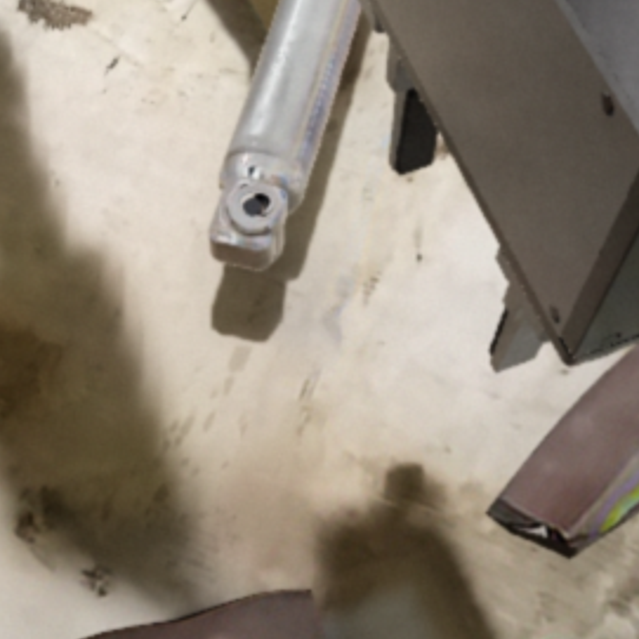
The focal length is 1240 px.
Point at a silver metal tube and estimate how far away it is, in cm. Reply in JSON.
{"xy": [298, 97], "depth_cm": 52.6}
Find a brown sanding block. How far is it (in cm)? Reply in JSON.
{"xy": [614, 446], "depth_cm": 48.8}
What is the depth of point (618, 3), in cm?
22.6
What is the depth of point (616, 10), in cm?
22.6
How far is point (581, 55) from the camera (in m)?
0.224
